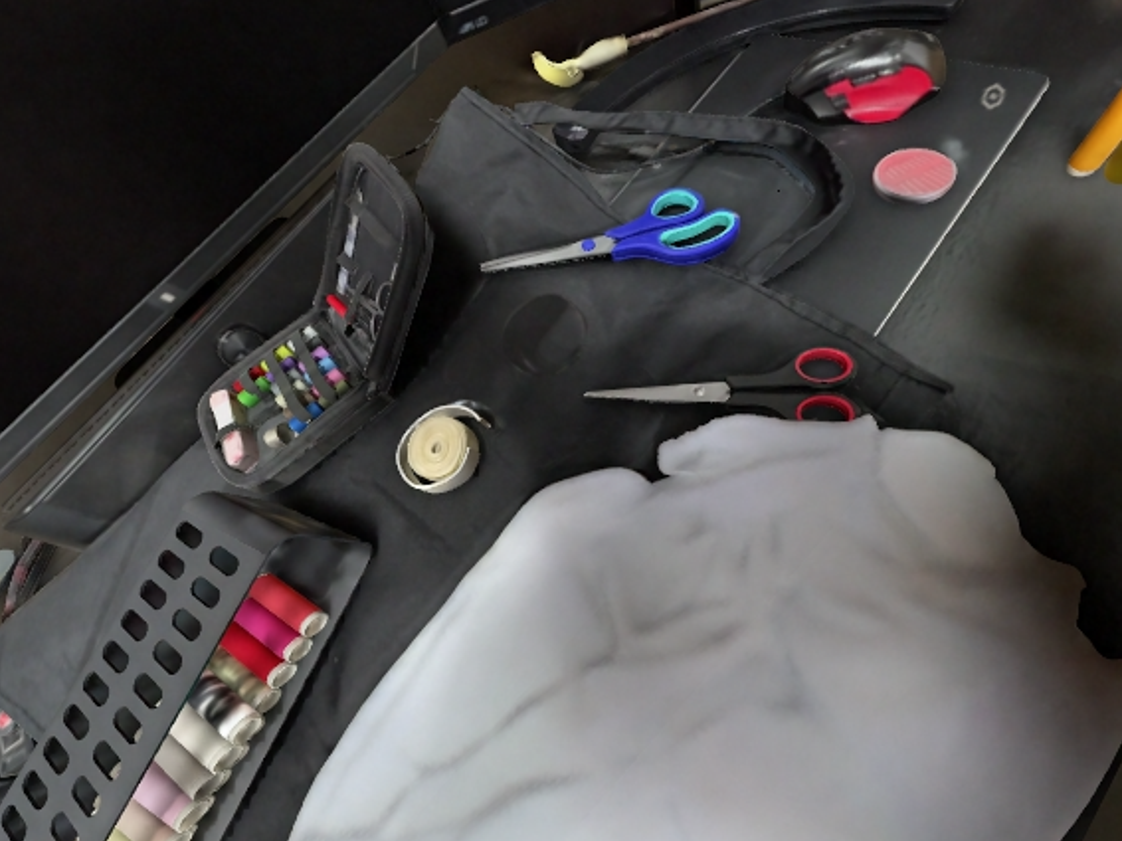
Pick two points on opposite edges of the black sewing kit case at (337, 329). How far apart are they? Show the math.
Physical size ~ 23.3 cm
Edges: (246, 488), (416, 194)
Size in pixels = sqrt((416 - 246)**2 + (488 - 194)**2) = 340 px
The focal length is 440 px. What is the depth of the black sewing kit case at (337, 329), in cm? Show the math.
Depth = focal length * physical size / size in pixels = 440 * 23.3 / 340 = 30.2 cm
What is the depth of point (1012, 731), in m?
0.202
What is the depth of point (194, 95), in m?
0.292
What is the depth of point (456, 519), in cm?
31.1
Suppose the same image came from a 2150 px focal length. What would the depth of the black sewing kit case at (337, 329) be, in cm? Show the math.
Depth = focal length * physical size / size in pixels = 2150 * 23.3 / 340 = 147.3 cm
